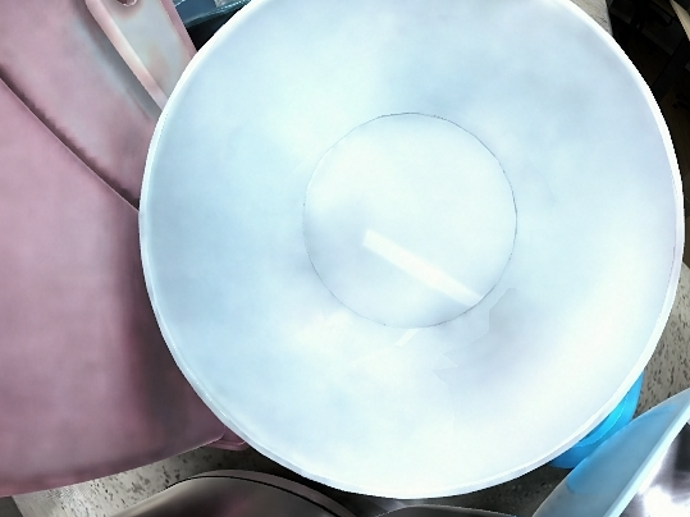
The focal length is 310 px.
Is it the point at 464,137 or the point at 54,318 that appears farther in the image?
the point at 464,137

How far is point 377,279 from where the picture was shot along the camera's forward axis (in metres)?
0.115

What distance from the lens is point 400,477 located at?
0.066 meters

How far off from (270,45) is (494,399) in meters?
0.129

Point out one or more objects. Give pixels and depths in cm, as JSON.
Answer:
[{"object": "peeler", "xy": [137, 41], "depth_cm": 6.8}, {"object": "light blue bowl", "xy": [583, 494], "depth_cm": 6.3}]

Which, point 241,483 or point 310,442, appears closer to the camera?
point 310,442

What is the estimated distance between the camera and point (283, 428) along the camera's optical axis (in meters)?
0.078

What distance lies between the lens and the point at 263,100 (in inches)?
3.68

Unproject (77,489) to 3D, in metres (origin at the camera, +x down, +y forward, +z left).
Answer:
(0.188, 0.127, 0.213)

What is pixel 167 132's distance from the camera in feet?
0.249

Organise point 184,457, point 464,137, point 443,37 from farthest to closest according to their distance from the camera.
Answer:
point 184,457 > point 464,137 > point 443,37

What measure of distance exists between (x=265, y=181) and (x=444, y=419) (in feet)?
0.335

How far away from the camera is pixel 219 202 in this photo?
0.323 ft

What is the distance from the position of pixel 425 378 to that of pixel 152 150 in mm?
114

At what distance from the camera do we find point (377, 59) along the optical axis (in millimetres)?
92

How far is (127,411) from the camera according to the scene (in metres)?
0.074

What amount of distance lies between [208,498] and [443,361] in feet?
0.376

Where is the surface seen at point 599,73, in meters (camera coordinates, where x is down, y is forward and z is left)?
(-0.048, 0.050, -0.067)
